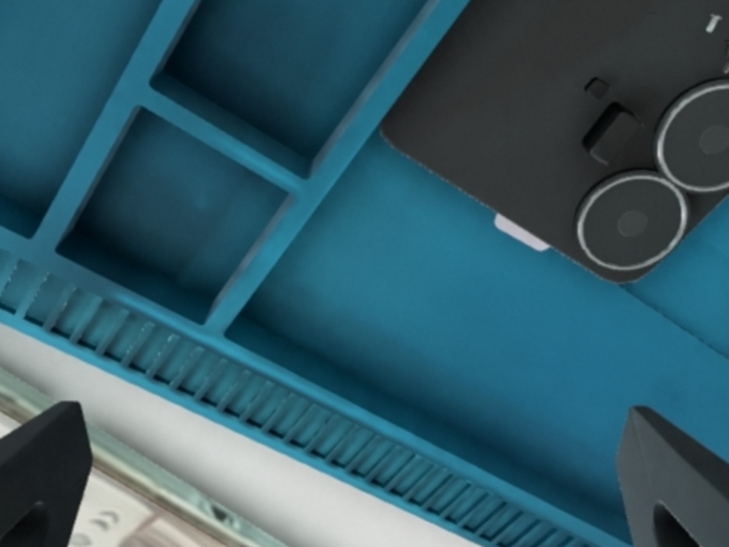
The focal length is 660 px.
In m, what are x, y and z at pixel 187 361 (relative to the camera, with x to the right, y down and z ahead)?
(-0.042, 0.020, 0.164)

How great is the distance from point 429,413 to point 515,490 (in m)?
0.031

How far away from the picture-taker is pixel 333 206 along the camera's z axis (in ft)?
0.468

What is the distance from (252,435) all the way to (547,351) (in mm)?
78

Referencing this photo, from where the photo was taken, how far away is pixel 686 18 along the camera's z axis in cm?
11.5

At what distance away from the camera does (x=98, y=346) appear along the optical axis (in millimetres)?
162

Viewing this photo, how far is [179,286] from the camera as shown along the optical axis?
15.4 cm

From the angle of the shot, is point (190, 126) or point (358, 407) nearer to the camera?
point (190, 126)

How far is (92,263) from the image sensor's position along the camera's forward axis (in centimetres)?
14.4

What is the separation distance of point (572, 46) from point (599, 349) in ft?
0.257

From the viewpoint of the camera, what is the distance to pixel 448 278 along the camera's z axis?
0.152 m

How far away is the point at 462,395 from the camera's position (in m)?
0.172

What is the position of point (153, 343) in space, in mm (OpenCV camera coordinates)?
(-50, 16, 163)

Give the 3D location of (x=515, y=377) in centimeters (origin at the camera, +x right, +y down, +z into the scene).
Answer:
(3.9, 2.6, 16.8)

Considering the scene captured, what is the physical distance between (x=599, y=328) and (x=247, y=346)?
84 mm

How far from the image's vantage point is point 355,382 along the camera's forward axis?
0.168 metres

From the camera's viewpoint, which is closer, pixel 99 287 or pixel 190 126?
pixel 190 126

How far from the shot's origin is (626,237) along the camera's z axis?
13.9cm

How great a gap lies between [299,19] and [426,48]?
0.084 feet

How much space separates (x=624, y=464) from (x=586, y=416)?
0.064 m
